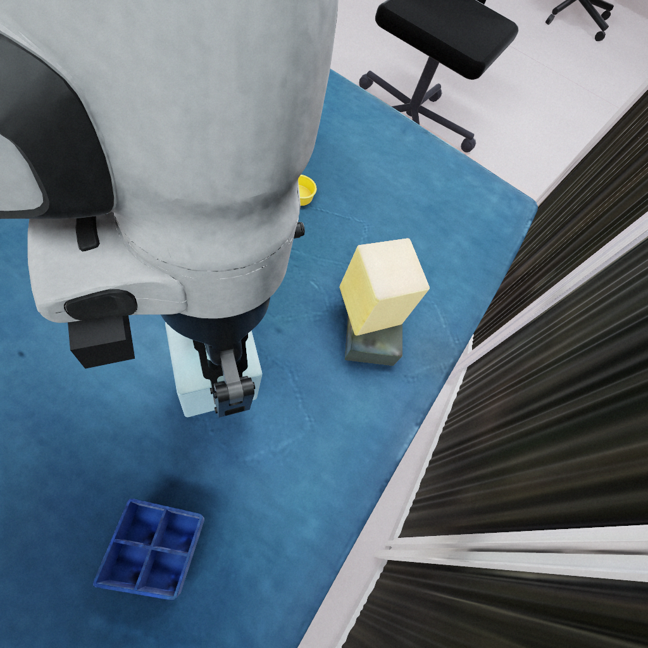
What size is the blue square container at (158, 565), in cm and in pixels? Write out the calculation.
Real span ≈ 6.5 cm
Edge pixels: (111, 538), (190, 564)
Span in the image = √((190 - 111)² + (564 - 538)²) = 83 px
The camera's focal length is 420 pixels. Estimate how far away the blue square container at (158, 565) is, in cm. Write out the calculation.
Distance = focal length × real span / span in the image = 420 × 6.5 / 83 = 32.9 cm
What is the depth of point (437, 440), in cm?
117.1
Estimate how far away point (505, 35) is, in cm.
153.9
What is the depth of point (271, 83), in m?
0.118
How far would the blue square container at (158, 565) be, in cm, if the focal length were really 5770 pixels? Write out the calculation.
Distance = focal length × real span / span in the image = 5770 × 6.5 / 83 = 451.9 cm
